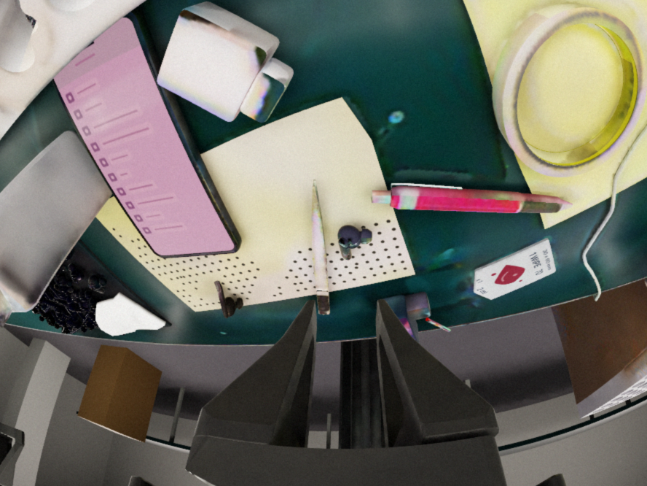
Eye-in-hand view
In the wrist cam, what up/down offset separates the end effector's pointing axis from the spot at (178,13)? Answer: 5.0in up
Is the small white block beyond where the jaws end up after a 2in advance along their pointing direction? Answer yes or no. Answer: no
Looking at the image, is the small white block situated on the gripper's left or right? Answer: left
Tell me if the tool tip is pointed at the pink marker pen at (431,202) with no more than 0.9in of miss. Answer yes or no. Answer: no
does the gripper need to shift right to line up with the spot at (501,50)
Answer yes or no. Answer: yes
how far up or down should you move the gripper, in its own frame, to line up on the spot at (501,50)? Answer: 4.2in up
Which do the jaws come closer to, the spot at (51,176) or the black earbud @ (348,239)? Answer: the black earbud @ (348,239)
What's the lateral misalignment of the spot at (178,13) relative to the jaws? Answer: 3.0in left
